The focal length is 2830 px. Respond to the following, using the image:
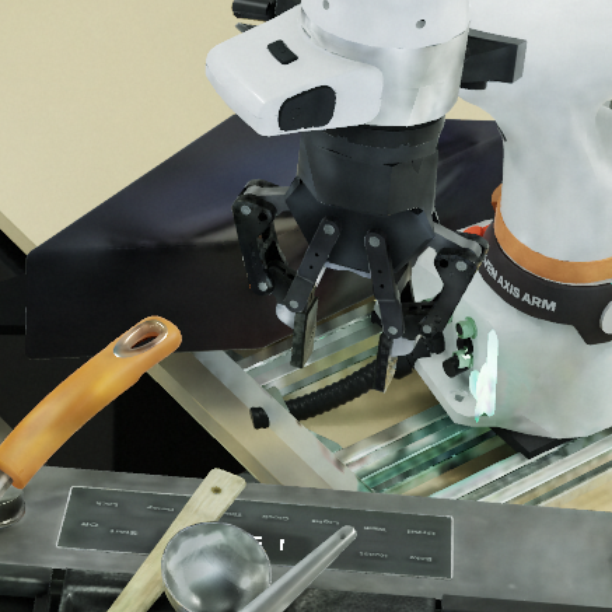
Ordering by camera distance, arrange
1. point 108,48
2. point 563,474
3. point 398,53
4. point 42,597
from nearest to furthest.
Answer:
point 398,53 < point 42,597 < point 563,474 < point 108,48

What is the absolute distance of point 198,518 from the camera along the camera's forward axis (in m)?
1.789

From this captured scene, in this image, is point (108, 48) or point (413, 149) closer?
point (413, 149)

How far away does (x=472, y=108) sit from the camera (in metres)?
2.548

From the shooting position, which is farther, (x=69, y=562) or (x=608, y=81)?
(x=608, y=81)

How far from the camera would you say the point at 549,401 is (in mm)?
2137

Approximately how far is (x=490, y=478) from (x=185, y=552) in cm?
43.7

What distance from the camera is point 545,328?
210.0 centimetres

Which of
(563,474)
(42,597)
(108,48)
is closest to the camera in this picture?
(42,597)

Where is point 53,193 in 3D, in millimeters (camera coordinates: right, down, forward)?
(-214, -95, 2406)

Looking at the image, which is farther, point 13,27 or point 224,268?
point 13,27

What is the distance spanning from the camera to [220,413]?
7.244 ft

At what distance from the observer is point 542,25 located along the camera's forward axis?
6.300ft

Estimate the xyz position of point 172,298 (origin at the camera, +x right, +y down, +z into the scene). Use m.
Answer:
(-0.101, -0.005, 2.161)

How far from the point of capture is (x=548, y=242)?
2054 mm

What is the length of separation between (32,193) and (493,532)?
0.693 meters

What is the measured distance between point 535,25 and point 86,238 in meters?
0.406

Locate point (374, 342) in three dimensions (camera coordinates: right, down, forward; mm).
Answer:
(54, 29, 2248)

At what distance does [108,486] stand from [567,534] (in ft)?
1.004

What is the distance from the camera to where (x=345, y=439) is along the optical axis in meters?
2.196

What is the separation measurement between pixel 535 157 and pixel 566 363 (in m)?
0.190

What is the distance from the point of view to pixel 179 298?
2163 millimetres

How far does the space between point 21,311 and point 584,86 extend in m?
0.513
